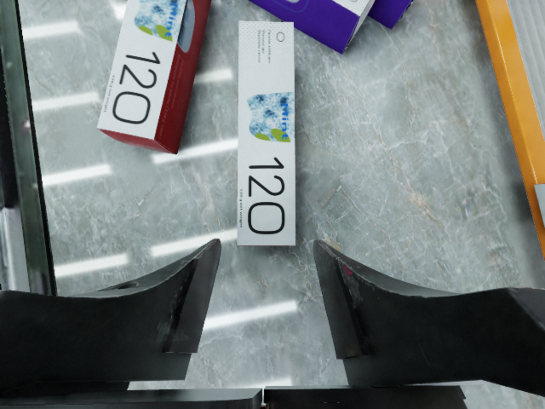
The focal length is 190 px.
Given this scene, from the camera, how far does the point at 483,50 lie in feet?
0.672

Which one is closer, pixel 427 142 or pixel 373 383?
pixel 373 383

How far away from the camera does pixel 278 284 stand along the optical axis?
0.186 meters

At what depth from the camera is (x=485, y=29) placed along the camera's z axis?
18.4 cm

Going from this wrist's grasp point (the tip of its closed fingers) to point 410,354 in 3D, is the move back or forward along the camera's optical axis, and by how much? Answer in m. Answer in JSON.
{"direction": "back", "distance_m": 0.086}

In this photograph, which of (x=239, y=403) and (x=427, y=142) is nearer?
(x=239, y=403)

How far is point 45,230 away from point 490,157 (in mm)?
470

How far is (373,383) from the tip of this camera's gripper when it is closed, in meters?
0.090

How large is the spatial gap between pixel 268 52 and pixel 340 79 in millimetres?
86

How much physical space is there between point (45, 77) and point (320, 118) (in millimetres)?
284

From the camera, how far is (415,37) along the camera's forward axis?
8.01 inches

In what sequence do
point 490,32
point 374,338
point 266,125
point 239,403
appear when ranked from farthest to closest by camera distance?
point 490,32 > point 266,125 > point 374,338 > point 239,403

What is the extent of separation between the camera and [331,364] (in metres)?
0.183

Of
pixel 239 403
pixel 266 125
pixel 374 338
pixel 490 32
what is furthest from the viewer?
pixel 490 32

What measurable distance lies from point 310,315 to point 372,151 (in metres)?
0.179

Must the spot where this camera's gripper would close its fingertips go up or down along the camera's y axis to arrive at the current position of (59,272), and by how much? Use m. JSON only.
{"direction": "down", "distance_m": 0.043}

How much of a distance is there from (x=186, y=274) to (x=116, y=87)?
6.52 inches

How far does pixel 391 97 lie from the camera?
0.654 feet

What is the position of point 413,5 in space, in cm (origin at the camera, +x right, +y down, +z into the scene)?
(15.5, -21.8, 20.5)

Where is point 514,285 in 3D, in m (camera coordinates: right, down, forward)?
(0.249, 0.083, 0.192)

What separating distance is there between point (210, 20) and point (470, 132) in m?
0.300

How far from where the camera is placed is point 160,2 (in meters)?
0.156

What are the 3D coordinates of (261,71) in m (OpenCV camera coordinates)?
(-0.009, -0.111, 0.155)

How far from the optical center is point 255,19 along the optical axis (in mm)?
199

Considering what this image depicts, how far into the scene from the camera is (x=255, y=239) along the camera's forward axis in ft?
0.485

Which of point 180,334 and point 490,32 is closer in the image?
point 180,334

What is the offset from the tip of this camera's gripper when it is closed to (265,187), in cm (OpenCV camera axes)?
(-0.1, -3.7, 1.4)
